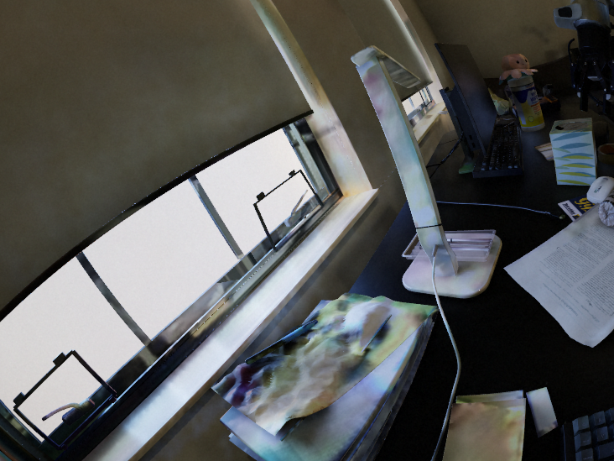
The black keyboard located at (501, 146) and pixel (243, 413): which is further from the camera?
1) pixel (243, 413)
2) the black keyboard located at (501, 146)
2
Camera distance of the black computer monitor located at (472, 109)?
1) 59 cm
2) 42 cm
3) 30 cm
1
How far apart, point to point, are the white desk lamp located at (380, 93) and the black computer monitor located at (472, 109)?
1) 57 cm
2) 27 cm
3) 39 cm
3
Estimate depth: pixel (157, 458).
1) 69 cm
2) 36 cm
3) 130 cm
2
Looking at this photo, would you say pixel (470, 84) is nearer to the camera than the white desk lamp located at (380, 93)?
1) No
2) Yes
1
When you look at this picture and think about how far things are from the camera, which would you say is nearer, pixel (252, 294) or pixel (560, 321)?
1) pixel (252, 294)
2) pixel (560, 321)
2
